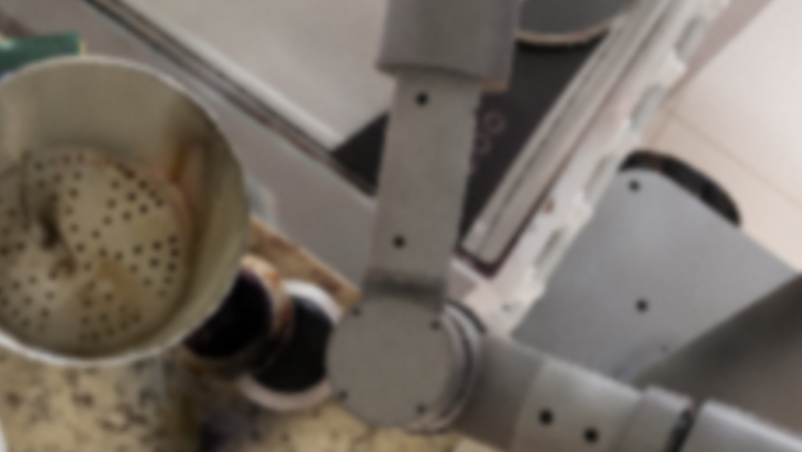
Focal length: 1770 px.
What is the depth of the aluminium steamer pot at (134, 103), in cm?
103.9
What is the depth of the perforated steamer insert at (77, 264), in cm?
110.8
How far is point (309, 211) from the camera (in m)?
1.391
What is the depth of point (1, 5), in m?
1.392
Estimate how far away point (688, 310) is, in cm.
197.8
